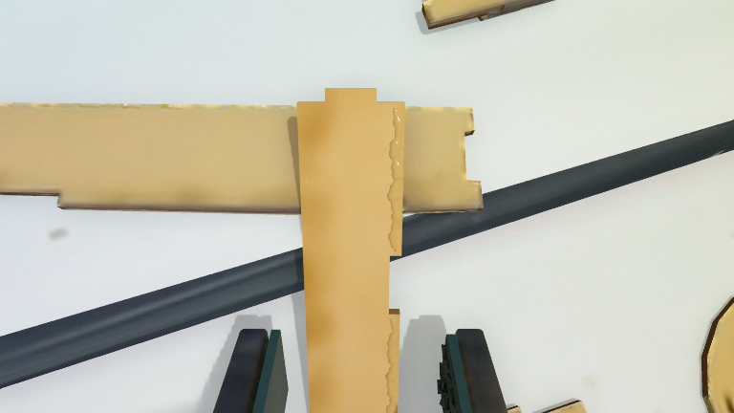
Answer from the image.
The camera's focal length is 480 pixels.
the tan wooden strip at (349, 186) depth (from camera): 9.8 centimeters.
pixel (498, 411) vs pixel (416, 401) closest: Pixel (498, 411).
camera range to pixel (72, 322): 11.0 centimeters.
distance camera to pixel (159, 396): 12.0 centimeters.
